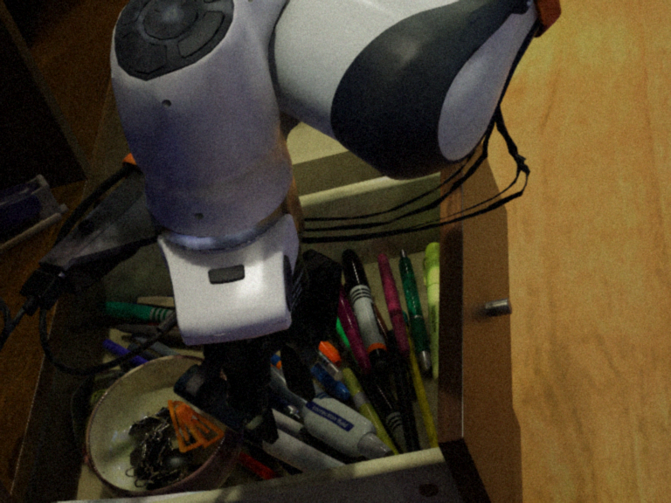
- camera to the spot at pixel x=284, y=365 longer than camera to the spot at pixel x=121, y=280? Yes or no?
- no
- So is the black pen @ x=399, y=385 further from the camera than 0.7 m, would you say? Yes or no?
- yes
- Compared to the spot at pixel x=234, y=400, how much farther from the lens is the spot at pixel x=550, y=291?
- about 1.64 m
- In this picture, how far from the camera is the spot at pixel x=480, y=96?
- about 1.06 m
- Work out how far the spot at pixel x=501, y=256 is from the camera's viewpoint.
- about 1.42 m
- Depth to the spot at pixel x=79, y=319, please.
- about 1.54 m
- Estimate the real-world distance between the spot at pixel x=79, y=319 and the black pen @ x=399, y=385.
- about 0.32 m
